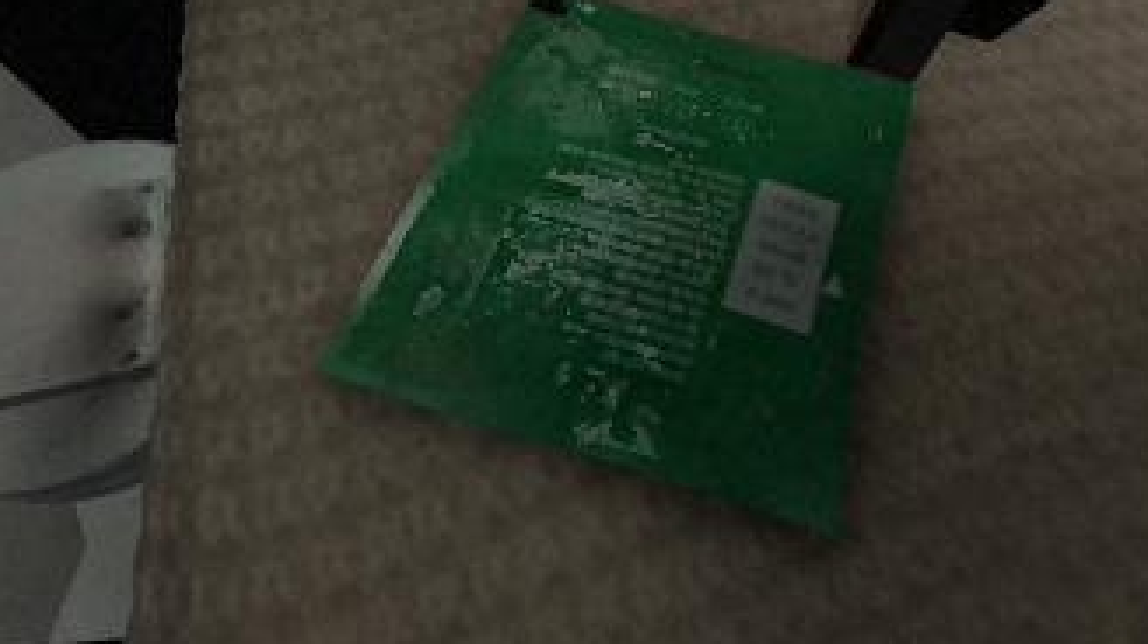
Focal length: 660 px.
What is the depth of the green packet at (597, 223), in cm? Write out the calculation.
Real size ≈ 8.3 cm
Edges: (427, 170), (865, 307)
Size in the image = √((865 - 427)² + (307 - 170)²) = 459 px
Distance from the camera = focal length · real size / size in the image = 660 · 8.3 / 459 = 11.9 cm
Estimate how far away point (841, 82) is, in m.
0.141
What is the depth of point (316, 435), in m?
0.105
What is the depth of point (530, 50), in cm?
13.9
